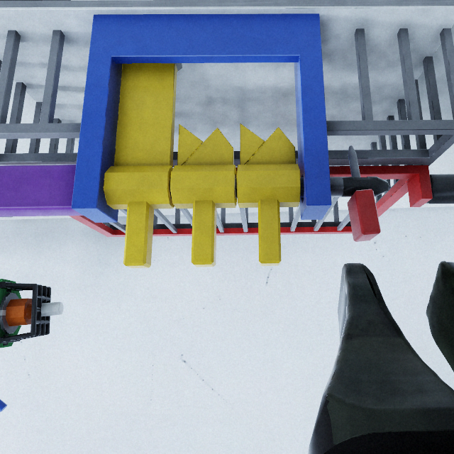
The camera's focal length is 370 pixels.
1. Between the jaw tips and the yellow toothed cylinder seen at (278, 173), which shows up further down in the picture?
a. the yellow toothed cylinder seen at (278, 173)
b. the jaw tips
b
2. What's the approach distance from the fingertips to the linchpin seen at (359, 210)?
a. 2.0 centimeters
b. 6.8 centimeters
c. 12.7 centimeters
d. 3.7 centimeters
d
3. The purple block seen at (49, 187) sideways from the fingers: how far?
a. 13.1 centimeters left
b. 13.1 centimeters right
a
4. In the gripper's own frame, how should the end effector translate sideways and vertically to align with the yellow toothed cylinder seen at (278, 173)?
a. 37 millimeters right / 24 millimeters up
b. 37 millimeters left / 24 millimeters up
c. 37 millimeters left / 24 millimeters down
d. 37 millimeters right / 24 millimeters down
b
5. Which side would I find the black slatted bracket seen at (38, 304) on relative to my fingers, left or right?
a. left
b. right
a
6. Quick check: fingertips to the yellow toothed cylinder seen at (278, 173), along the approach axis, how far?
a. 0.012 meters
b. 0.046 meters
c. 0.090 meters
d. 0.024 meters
b
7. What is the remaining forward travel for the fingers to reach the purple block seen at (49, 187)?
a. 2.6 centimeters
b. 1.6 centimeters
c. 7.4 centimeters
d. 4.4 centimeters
d
